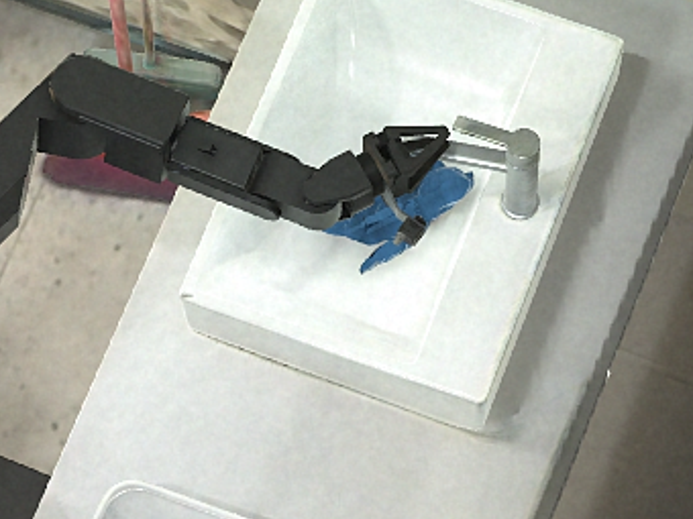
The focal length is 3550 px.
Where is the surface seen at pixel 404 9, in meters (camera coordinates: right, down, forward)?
(0.077, -0.331, 4.679)

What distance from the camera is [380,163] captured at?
431.4 cm

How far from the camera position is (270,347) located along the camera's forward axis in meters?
4.557

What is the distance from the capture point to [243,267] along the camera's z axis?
181.06 inches

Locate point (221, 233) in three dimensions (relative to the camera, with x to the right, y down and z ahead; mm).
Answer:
(-161, -34, 4545)

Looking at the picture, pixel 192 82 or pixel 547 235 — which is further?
pixel 192 82

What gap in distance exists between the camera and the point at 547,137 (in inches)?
179.66

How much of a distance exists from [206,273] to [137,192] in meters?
1.038

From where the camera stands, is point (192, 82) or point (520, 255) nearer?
point (520, 255)

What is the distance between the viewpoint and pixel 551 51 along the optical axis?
4605mm

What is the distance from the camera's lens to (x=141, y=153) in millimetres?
4328

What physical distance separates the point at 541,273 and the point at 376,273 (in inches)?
8.45

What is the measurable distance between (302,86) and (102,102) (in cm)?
42.0

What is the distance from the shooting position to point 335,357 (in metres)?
4.489

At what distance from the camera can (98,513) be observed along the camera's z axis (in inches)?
174.40

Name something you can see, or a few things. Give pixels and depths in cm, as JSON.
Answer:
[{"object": "sink tap", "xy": [526, 190], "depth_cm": 443.9}]

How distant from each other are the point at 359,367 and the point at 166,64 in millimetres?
1181

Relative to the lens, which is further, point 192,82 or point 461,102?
point 192,82
